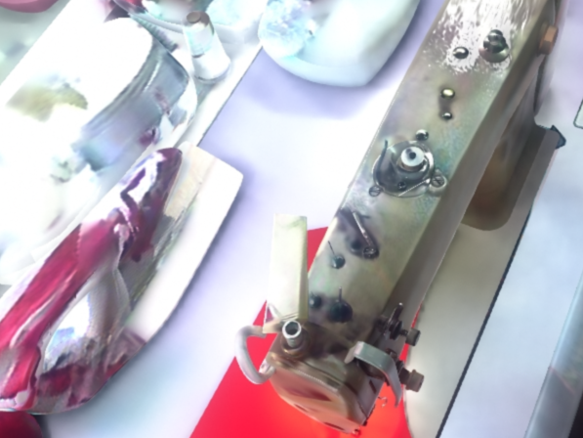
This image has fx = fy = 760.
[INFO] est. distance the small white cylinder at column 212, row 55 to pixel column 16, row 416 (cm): 56
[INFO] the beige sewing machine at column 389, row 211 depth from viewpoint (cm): 68
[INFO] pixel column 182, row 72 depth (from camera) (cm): 108
